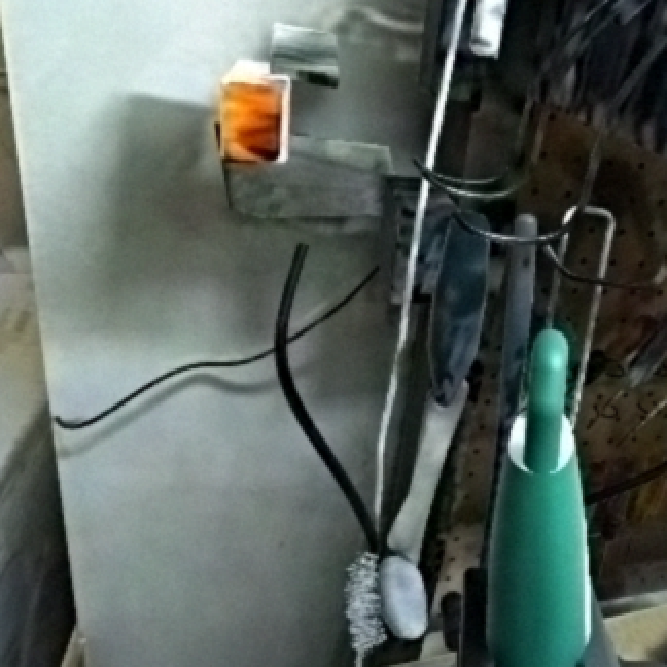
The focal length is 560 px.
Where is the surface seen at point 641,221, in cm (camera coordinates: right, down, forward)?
(22.8, -8.2, 35.7)

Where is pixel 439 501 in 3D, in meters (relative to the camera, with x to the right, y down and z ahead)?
(0.092, 0.121, 0.449)

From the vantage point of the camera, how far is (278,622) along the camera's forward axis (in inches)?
23.46

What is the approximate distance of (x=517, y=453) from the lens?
9.6cm

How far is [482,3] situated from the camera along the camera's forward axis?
0.200 m

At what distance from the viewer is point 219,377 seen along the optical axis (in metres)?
0.448

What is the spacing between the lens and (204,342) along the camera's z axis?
431mm

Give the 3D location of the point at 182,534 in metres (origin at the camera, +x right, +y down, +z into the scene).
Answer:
(-0.098, 0.145, 0.525)

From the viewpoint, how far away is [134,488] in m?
0.496

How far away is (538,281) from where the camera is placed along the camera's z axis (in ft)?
1.255

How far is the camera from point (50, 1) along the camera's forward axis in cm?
31.4

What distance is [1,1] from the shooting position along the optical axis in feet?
1.031

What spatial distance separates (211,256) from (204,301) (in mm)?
34
